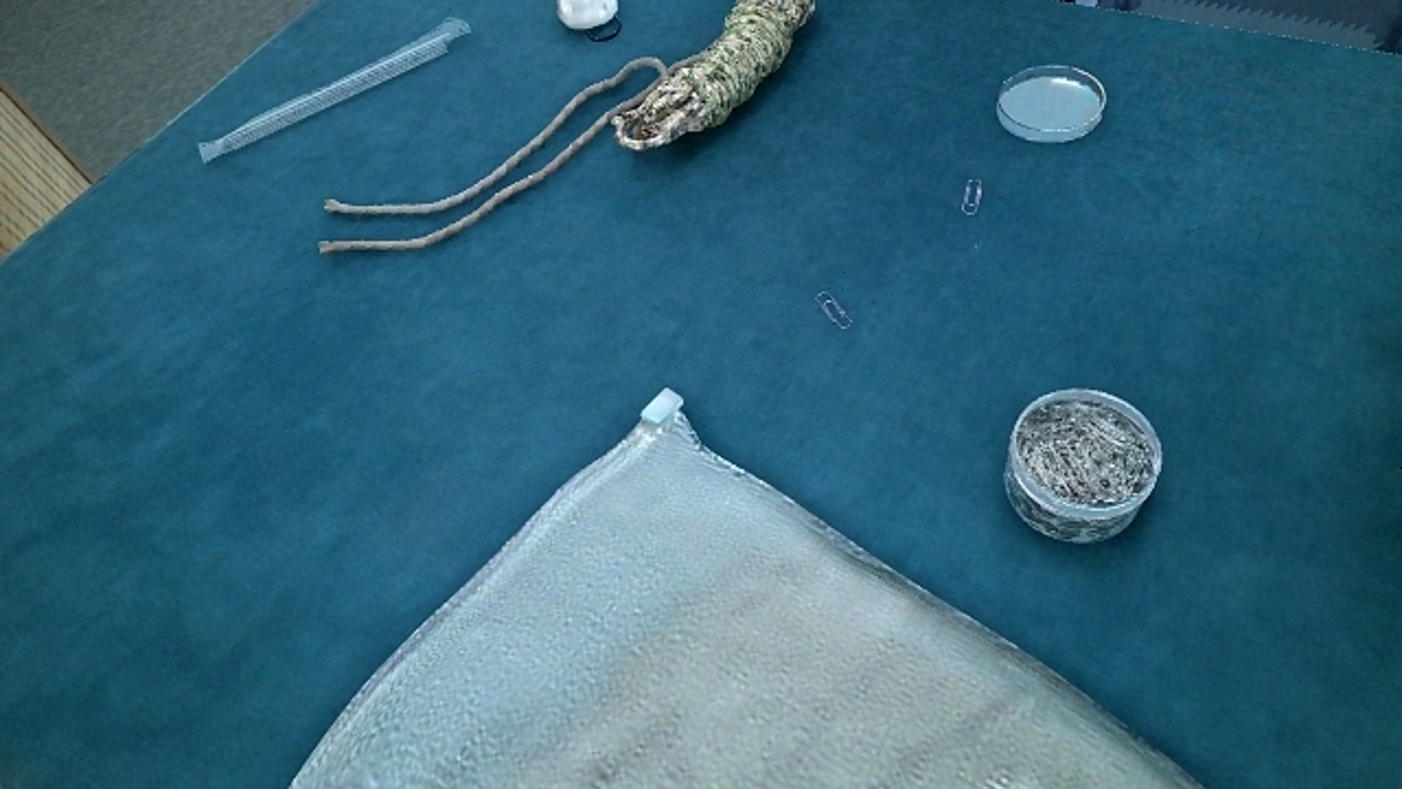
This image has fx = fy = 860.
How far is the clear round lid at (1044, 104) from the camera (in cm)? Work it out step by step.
Physical size ≈ 6.1 cm
Opposite edges: (997, 104), (1103, 104)
Size in the image = 1103 - 997 = 106 px
Depth = focal length × physical size / size in the image = 860 × 6.1 / 106 = 49.5 cm
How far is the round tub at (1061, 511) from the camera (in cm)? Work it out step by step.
Physical size ≈ 6.5 cm
Opposite edges: (1053, 534), (1109, 394)
Size in the image = √((1109 - 1053)² + (534 - 394)²) = 151 px
Depth = focal length × physical size / size in the image = 860 × 6.5 / 151 = 37.0 cm
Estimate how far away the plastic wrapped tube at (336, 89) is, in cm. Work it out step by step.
Physical size ≈ 22.1 cm
Opposite edges: (201, 158), (468, 24)
Size in the image = √((468 - 201)² + (158 - 24)²) = 299 px
Depth = focal length × physical size / size in the image = 860 × 22.1 / 299 = 63.6 cm
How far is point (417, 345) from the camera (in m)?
0.50
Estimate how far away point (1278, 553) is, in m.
0.36
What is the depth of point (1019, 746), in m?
0.31
